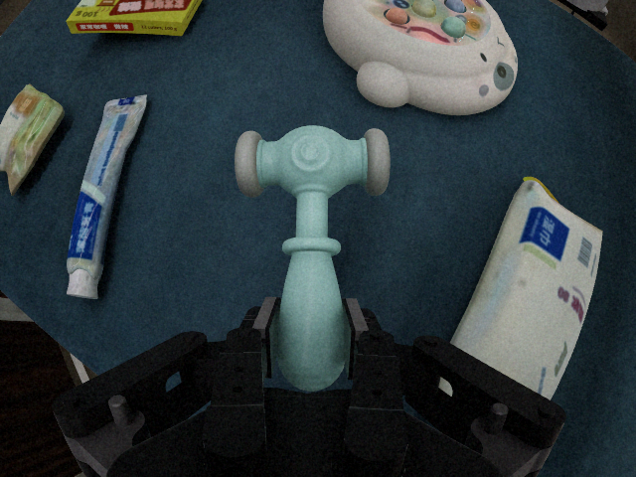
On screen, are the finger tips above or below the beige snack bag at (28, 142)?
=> below
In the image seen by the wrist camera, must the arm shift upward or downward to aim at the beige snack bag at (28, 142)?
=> up
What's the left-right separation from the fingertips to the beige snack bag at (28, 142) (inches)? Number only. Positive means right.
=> -11.8
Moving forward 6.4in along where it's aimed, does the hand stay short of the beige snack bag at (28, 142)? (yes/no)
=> no
